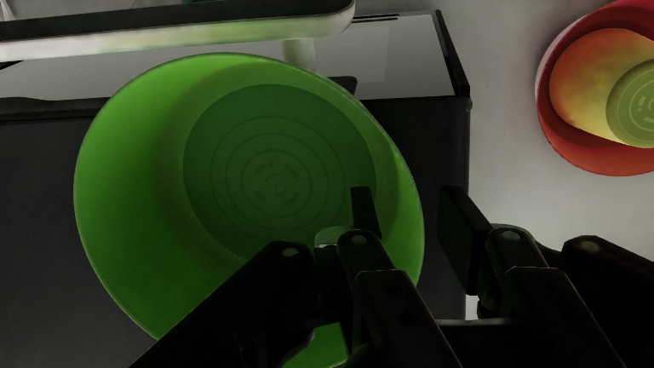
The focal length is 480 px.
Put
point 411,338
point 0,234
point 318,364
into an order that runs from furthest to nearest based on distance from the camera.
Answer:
point 0,234 → point 318,364 → point 411,338

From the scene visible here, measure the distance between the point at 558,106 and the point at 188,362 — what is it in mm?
347

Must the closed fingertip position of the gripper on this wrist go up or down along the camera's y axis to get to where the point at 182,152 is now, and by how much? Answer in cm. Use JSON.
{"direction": "up", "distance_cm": 2.3}

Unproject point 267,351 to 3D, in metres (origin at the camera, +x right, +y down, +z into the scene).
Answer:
(-0.015, 0.042, 0.119)

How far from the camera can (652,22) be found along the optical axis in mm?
337

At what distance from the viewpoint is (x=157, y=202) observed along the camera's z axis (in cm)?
20.4

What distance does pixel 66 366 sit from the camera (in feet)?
0.86

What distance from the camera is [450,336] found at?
0.10 meters

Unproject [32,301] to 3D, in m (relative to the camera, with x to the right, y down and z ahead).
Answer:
(-0.154, 0.062, 0.249)

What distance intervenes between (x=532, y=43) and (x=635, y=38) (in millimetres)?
67

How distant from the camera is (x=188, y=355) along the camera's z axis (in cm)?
8.6

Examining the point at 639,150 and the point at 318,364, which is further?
the point at 639,150

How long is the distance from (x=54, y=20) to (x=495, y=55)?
0.962 ft

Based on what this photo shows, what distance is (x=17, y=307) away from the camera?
25.2 centimetres

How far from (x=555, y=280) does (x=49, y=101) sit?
220mm

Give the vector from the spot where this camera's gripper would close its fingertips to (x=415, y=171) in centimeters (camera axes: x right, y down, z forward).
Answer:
(0.9, -1.5, 1.8)

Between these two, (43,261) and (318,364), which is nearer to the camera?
(318,364)

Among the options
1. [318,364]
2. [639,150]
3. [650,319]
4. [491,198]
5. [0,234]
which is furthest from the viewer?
[491,198]

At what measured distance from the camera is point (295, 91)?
186mm

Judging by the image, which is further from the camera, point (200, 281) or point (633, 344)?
point (200, 281)

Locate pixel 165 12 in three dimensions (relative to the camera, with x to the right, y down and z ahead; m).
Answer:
(-0.064, -0.068, 0.189)

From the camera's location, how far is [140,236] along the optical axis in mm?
193

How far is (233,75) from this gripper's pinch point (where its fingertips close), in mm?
83

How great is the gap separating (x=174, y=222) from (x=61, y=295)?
0.09 m

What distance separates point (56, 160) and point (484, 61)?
11.69 inches

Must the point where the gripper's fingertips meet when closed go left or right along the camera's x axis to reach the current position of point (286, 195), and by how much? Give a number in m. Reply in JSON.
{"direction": "left", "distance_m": 0.044}

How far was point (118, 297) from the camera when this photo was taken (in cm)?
17.8
